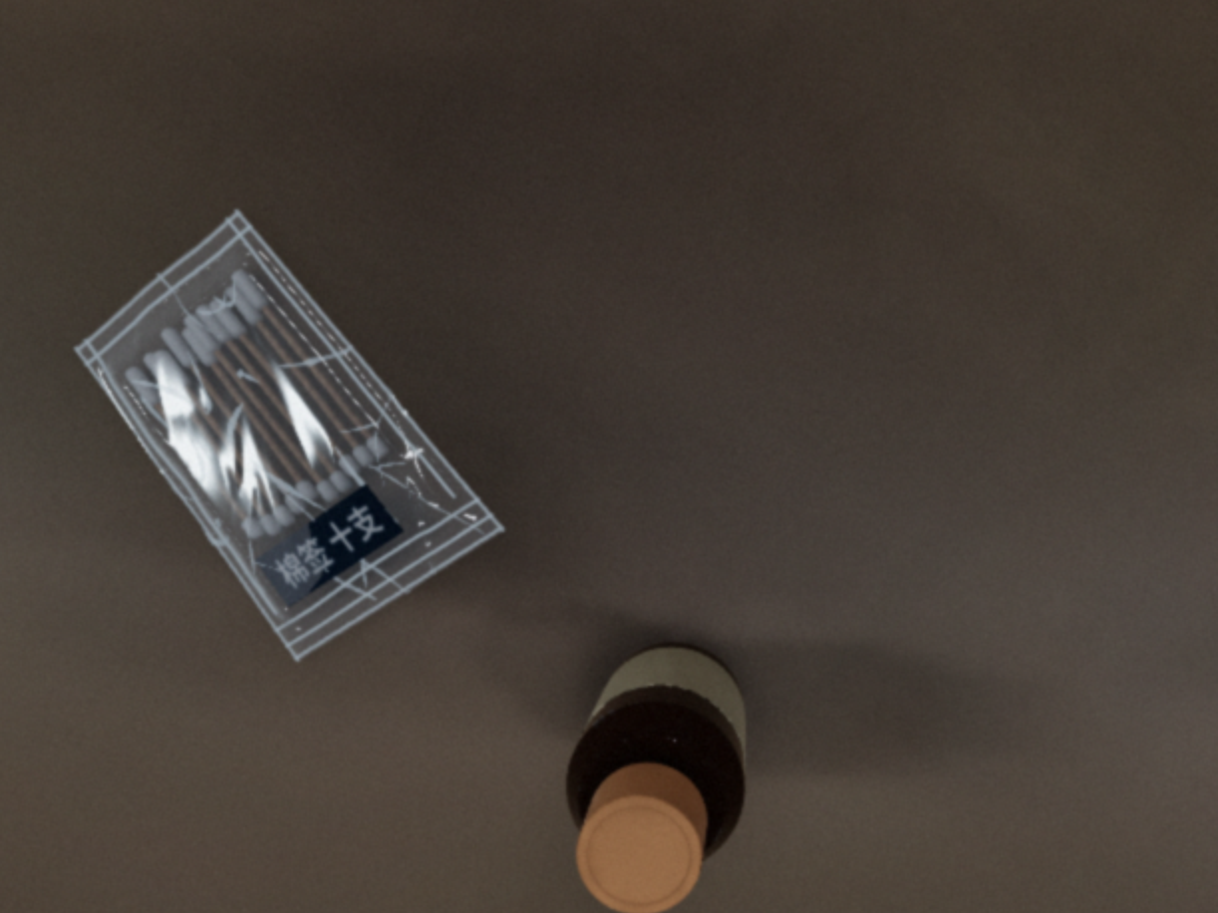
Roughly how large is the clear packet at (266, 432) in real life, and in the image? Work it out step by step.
Real size ~ 11.7 cm
Edge pixels: (145, 285), (401, 595)
Size in pixels = sqrt((401 - 145)**2 + (595 - 285)**2) = 402 px
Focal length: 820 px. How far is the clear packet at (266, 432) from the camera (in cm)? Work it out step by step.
Distance from the camera = focal length * real size / size in pixels = 820 * 11.7 / 402 = 23.9 cm
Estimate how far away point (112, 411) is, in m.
0.249
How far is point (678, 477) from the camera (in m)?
0.249
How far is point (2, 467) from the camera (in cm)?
25.2
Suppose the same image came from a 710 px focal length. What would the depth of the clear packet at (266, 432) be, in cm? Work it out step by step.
Distance from the camera = focal length * real size / size in pixels = 710 * 11.7 / 402 = 20.7 cm
